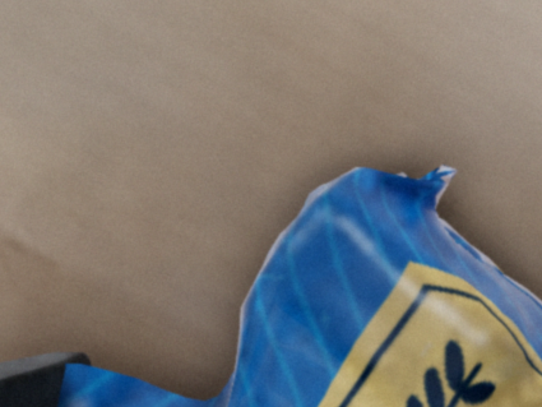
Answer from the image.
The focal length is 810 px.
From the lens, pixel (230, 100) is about 5 inches away.
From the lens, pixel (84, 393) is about 4 inches away.
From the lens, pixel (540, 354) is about 4 inches away.
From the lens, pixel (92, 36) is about 5 inches away.
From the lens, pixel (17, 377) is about 3 inches away.
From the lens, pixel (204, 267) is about 5 inches away.
